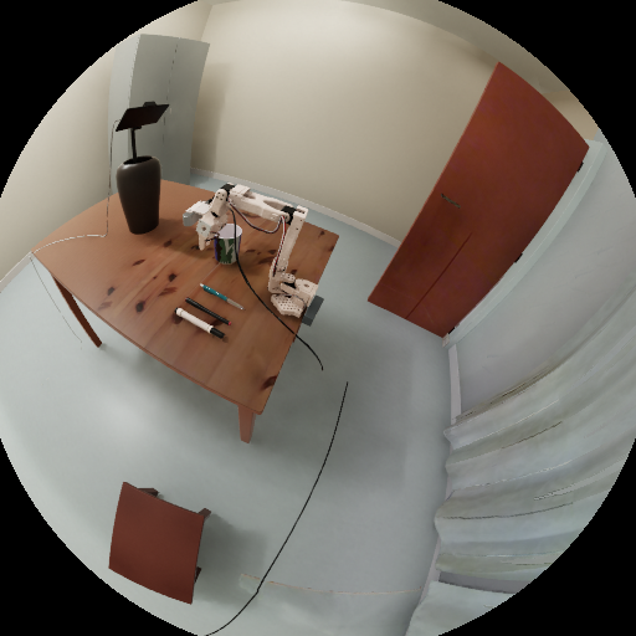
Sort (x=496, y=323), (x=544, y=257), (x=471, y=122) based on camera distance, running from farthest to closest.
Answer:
(x=496, y=323) → (x=544, y=257) → (x=471, y=122)

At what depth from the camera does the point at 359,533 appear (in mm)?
797

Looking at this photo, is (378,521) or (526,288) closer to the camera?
(378,521)

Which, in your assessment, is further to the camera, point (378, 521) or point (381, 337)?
point (381, 337)

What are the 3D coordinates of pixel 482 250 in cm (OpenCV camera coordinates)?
(110.2, -45.3, 125.4)

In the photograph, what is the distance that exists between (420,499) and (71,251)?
2001 mm

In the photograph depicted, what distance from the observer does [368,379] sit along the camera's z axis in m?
1.411

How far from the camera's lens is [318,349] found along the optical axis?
57.02 inches

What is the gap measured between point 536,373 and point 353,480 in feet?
3.618

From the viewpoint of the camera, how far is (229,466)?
0.878m

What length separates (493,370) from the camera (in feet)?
3.891

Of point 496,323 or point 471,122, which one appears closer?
point 471,122

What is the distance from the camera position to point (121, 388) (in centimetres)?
89.4

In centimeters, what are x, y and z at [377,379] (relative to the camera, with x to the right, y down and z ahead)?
(37.7, 39.3, 142.9)

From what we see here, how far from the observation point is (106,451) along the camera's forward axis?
2.191ft

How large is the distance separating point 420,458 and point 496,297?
3.977 ft

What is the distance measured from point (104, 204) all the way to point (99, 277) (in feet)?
1.902

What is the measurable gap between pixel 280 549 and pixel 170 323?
106.1 centimetres

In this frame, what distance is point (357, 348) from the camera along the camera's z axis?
154.3 centimetres

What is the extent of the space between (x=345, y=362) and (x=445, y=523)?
46.00 inches

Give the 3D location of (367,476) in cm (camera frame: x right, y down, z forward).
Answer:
(25.7, 83.0, 101.5)

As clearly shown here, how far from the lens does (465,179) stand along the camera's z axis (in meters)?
1.008

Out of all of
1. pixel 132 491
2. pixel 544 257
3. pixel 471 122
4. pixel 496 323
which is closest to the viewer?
pixel 132 491
